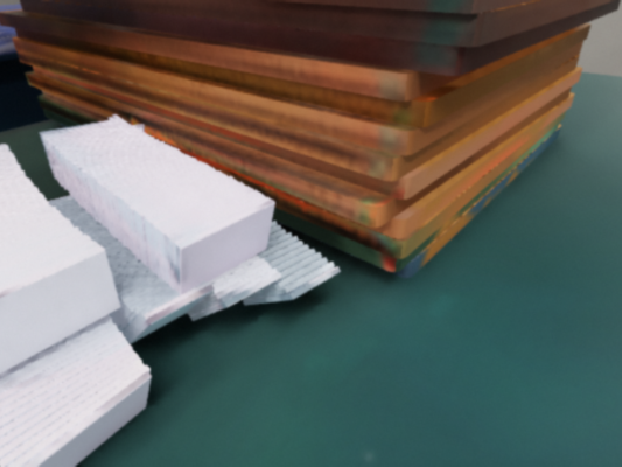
Going straight from the spot at <510, 344> to the orange-brown tray at pixel <316, 182> covers 3 inches.
Out of the spot at <191, 61> and the orange-brown tray at pixel <316, 182>, the one further from the camera is the spot at <191, 61>.
Along the camera's viewing axis, the brown tray at pixel <341, 49> is 6 inches out.
The brown tray at pixel <341, 49> and the spot at <607, 7> sit about 7 inches from each other.
Measured from the camera, the farther of the spot at <235, 300> and the spot at <341, 213> is the spot at <341, 213>.
The actual distance between the spot at <191, 61> and the spot at <341, 213> is close to 4 inches.
Along the camera's viewing axis, the spot at <137, 287> is 5 inches out.
As far as I can tell, the spot at <510, 344> is 6 inches from the camera.
